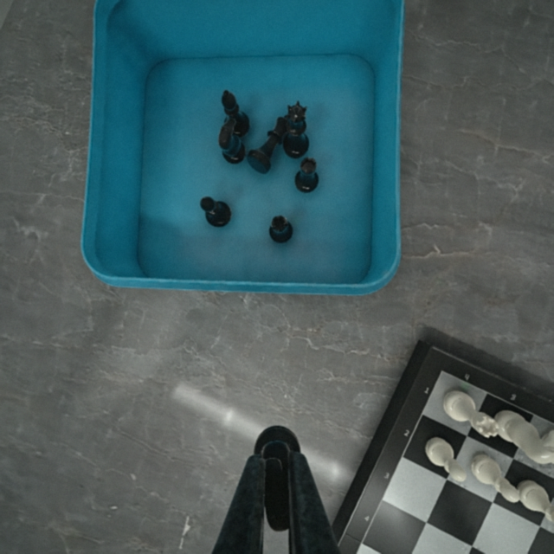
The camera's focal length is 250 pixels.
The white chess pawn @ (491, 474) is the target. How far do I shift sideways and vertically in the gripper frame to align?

Right by 13.2 centimeters / down by 7.5 centimeters.

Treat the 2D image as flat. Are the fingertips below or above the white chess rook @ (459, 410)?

Below.

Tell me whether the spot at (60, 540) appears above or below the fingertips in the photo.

Below.

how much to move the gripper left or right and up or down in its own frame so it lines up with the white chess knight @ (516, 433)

Right by 14.4 centimeters / down by 4.8 centimeters.

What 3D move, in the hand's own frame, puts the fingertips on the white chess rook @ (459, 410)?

Right by 11.4 centimeters / down by 3.9 centimeters / forward by 6.5 centimeters.

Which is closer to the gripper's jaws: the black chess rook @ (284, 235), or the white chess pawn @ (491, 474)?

The black chess rook.

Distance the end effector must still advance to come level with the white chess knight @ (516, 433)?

5.7 centimeters.

